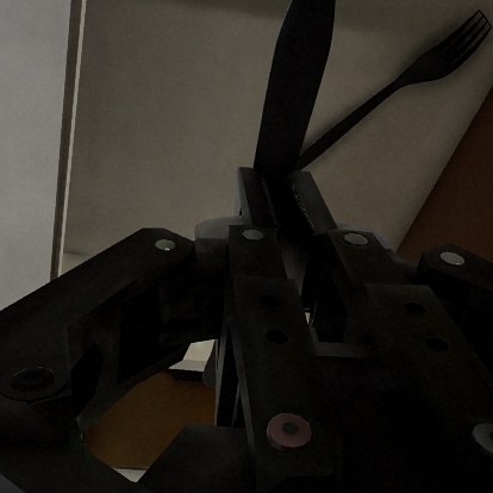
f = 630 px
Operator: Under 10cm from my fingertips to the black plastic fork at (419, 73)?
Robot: no
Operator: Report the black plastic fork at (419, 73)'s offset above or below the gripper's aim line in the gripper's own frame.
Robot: down 1.8cm
